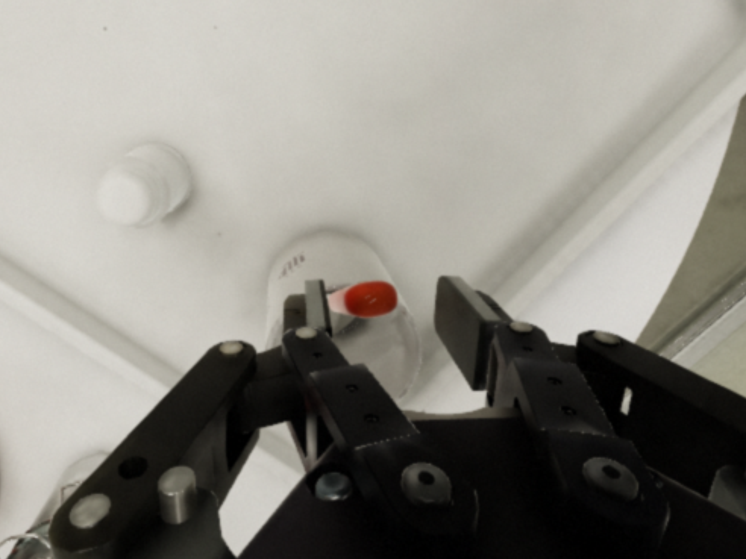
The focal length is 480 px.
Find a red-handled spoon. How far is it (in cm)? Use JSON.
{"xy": [366, 296], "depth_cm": 15.2}
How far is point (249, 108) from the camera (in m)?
0.296
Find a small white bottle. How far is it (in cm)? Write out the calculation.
Location: (147, 167)
Edge pixels: (123, 156), (163, 218)
Span in pixels = sqrt((163 - 123)^2 + (218 - 156)^2) = 74 px
Physical span: about 3.8 cm
Depth = focal length * physical span / span in pixels = 480 * 3.8 / 74 = 24.6 cm
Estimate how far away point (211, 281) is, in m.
0.329
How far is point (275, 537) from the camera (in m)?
0.068
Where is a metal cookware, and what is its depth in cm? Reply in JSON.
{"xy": [37, 552], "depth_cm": 28.9}
